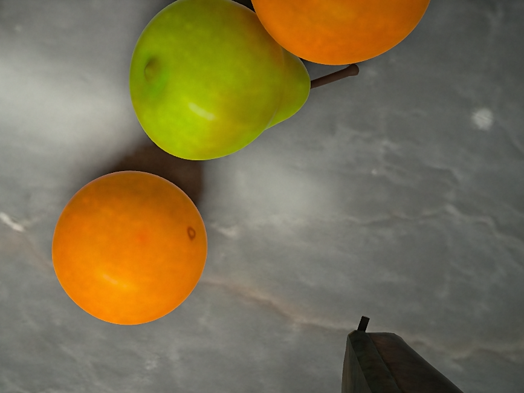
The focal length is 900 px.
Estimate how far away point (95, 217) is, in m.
0.18
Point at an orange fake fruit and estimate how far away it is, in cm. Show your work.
Position in the image: (111, 251)
Endpoints: (74, 302), (184, 192)
Size in pixels = sqrt((184 - 74)^2 + (302 - 192)^2) = 156 px
True size ≈ 3.2 cm
Depth = focal length * true size / size in pixels = 900 * 3.2 / 156 = 18.5 cm
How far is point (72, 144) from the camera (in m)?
0.20
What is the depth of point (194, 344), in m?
0.23
